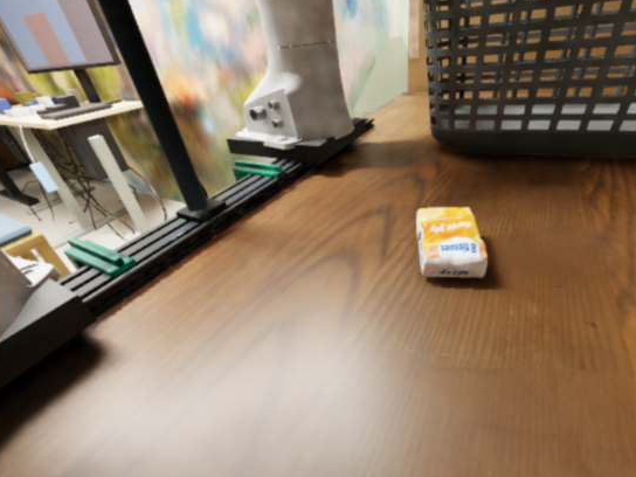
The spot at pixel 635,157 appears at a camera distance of 37.2 cm.
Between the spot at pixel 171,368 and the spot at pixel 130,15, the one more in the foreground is the spot at pixel 171,368.
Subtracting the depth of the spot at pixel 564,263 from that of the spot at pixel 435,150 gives 26.1 cm.
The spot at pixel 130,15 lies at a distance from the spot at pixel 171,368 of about 30.5 cm.
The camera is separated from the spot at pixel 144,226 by 149.1 cm.
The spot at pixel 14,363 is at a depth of 22.4 cm.
